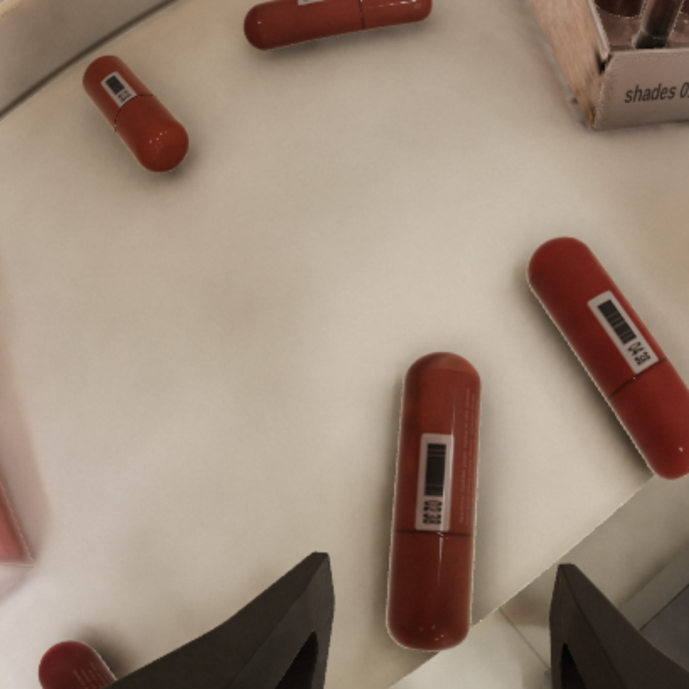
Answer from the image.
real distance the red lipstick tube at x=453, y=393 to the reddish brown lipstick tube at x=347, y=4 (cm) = 16.9
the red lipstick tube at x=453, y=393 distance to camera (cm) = 15.1
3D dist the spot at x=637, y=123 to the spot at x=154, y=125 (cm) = 17.8
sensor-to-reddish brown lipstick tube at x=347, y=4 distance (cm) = 22.0
